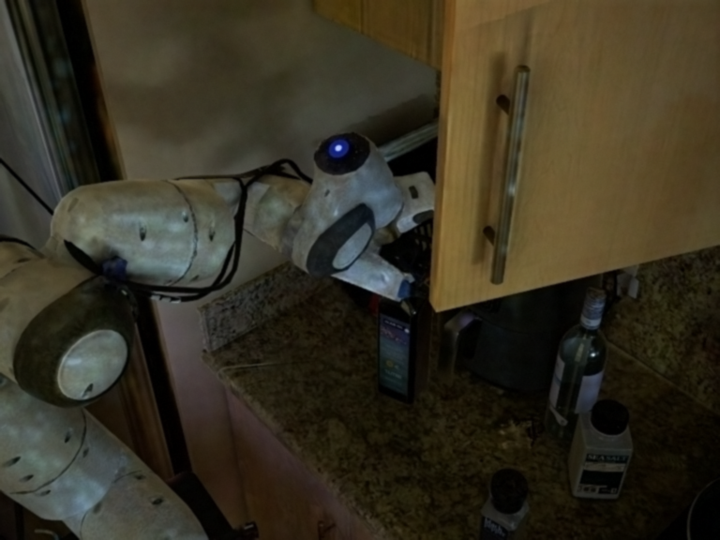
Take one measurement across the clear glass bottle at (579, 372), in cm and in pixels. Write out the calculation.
Actual size ≈ 7.4 cm
Edges: (555, 366), (601, 378)
Apparent size = √((601 − 555)² + (378 − 366)²) = 48 px
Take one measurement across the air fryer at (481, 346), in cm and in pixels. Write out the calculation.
Actual size ≈ 18.4 cm
Edges: (440, 345), (550, 350)
Apparent size = √((550 − 440)² + (350 − 345)²) = 110 px
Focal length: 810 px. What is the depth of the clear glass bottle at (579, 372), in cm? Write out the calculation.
Distance = focal length × actual size / apparent size = 810 × 7.4 / 48 = 124.9 cm
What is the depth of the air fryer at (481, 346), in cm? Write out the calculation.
Distance = focal length × actual size / apparent size = 810 × 18.4 / 110 = 135.5 cm
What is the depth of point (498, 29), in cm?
60.9
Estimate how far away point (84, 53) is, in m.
1.152
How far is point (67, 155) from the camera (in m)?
1.213
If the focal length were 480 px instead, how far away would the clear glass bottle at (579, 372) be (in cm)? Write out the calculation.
Distance = focal length × actual size / apparent size = 480 × 7.4 / 48 = 74.0 cm
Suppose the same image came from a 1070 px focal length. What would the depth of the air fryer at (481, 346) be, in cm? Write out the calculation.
Distance = focal length × actual size / apparent size = 1070 × 18.4 / 110 = 179.0 cm
